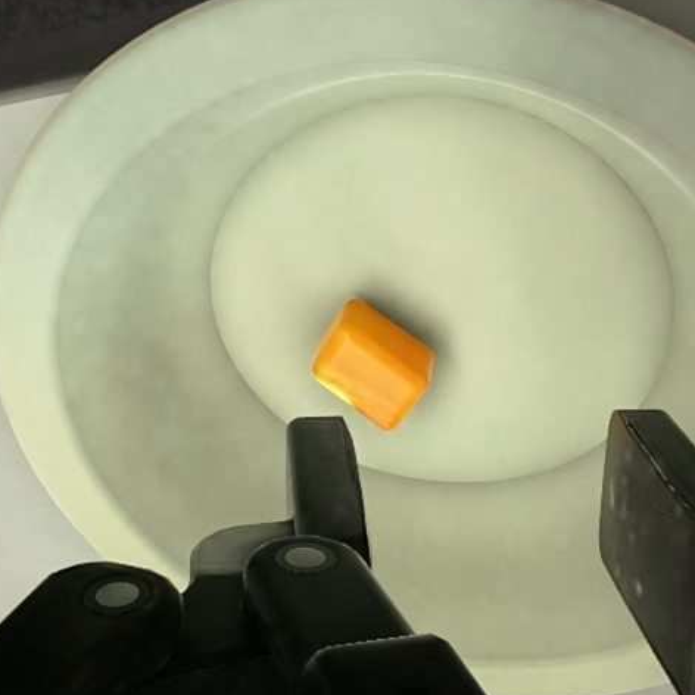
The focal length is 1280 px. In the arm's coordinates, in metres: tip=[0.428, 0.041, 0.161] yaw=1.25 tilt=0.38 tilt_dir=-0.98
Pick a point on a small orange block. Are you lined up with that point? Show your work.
Small orange block: at (371, 386)
Where the gripper would land: (499, 195)
Error right in the picture ≈ -0.020 m
Error up in the picture ≈ -0.037 m
Picture right, in the arm's axes = (cos(yaw), sin(yaw)) = (cos(1.25), sin(1.25)) = (0.315, 0.949)
Picture up, in the arm's axes = (-sin(yaw), cos(yaw)) = (-0.949, 0.315)
Move = error right × picture right + error up × picture up = -0.020 × (0.315, 0.949) + (-0.037) × (-0.949, 0.315) = (0.029, -0.031) m
Target = tip + move = (0.428, 0.041) + (0.029, -0.031) = (0.457, 0.010) m
Distance to move = √(0.029² + (-0.031)²) = 0.042 m
Lined up (within 0.02 m)? 0.042 ≥ 0.02, so no
